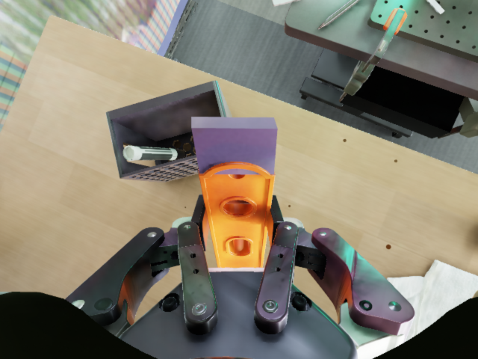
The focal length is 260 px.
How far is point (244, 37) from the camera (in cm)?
131.8
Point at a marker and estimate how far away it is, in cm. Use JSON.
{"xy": [143, 155], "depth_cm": 31.8}
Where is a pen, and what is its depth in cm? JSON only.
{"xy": [342, 8], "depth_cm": 43.8}
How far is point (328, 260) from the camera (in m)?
0.129
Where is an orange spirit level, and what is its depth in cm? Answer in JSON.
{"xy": [232, 150], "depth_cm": 13.3}
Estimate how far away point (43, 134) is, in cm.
45.3
